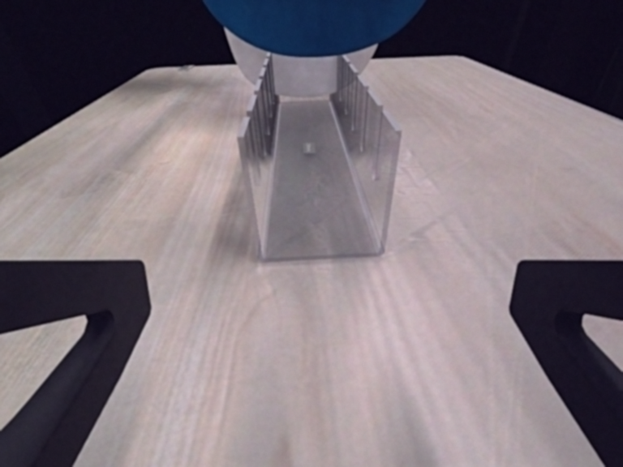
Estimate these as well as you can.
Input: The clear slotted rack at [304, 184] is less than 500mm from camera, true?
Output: yes
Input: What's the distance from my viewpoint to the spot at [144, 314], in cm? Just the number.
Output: 8
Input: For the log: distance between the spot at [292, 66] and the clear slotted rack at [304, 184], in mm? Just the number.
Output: 149
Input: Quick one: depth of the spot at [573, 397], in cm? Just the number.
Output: 6
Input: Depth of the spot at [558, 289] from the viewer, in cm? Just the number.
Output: 7
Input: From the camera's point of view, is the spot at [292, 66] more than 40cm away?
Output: no
